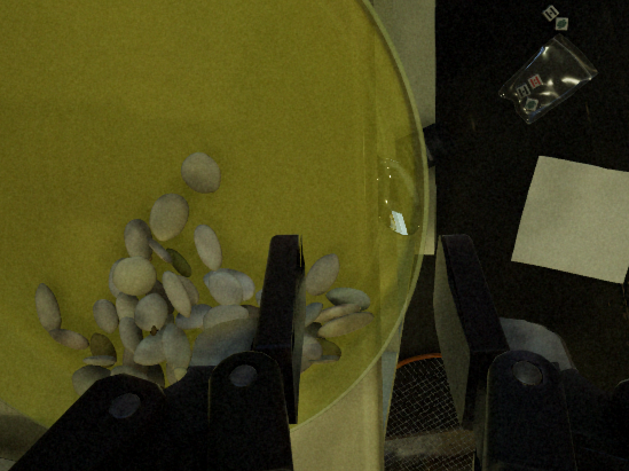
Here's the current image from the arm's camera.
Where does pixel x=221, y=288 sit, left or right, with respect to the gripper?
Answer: left
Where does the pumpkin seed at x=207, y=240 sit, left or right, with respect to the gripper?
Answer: left
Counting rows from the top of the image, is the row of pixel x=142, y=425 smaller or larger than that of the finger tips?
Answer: larger
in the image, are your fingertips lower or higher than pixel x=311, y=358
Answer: higher
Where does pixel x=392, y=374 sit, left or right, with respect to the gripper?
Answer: right
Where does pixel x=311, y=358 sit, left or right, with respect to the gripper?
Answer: left
